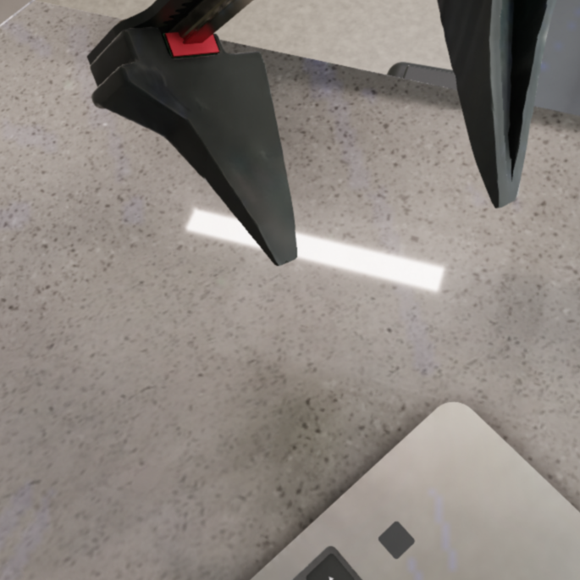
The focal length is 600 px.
Along the camera's viewing axis, the point at (306,140) is 381 millimeters out.
The point at (59,323) has a depth from the camera of 340 millimeters.
The camera is separated from the point at (141,229) by 364 millimeters.
Straight-line distance, the point at (483,288) to the point at (260,405): 134 millimeters.
